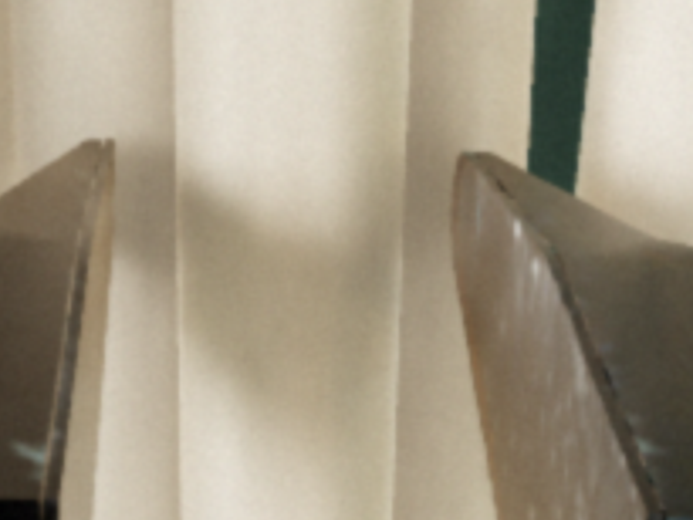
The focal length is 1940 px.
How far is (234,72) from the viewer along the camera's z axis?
0.407 feet

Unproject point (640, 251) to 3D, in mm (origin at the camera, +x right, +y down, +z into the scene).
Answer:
(16, 0, 106)

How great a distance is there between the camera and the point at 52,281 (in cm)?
9.6

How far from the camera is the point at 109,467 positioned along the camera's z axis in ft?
0.473

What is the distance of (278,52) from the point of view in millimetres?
123

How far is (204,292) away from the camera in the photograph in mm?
132

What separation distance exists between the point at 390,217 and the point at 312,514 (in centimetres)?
2.2

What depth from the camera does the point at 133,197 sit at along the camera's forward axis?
13.6 cm

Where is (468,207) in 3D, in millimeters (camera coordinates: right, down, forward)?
(8, -4, 131)

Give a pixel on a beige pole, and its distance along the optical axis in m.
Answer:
(312, 346), 0.131 m

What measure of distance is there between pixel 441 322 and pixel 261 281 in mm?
20

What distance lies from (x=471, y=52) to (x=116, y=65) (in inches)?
0.97

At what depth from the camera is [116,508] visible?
0.477 feet

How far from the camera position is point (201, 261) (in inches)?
5.17
